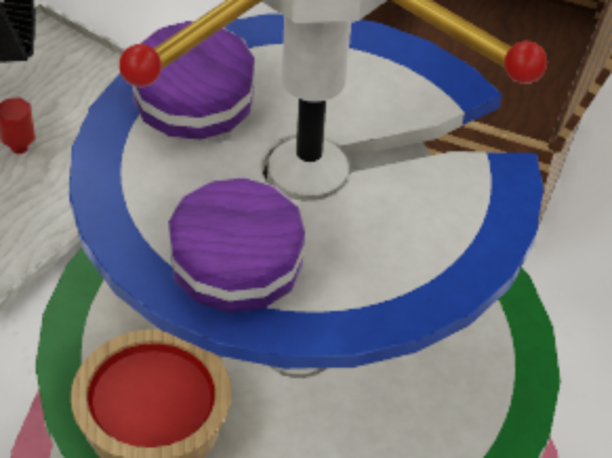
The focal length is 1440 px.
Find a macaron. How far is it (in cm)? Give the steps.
Position in the image: (240, 240)
Edges: (170, 252), (304, 237)
Size in the image = sqrt((304 - 170)^2 + (252 - 237)^2) = 135 px
True size: about 3.6 cm
Depth = focal length * true size / size in the image = 1440 * 3.6 / 135 = 38.4 cm
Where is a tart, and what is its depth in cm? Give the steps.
Position in the image: (167, 414)
Edges: (76, 371), (218, 435)
Size in the image = sqrt((218 - 76)^2 + (435 - 371)^2) = 156 px
True size: about 5.3 cm
Depth = focal length * true size / size in the image = 1440 * 5.3 / 156 = 48.9 cm
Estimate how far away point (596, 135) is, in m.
0.793
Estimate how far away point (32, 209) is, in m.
0.743
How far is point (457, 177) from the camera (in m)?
0.427
